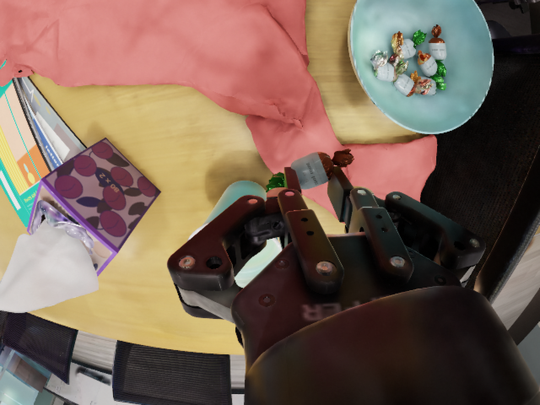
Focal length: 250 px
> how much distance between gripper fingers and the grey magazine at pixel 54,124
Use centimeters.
37.3
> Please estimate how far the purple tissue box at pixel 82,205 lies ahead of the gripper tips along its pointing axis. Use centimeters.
2.7
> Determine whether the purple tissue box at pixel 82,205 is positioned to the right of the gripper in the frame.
No
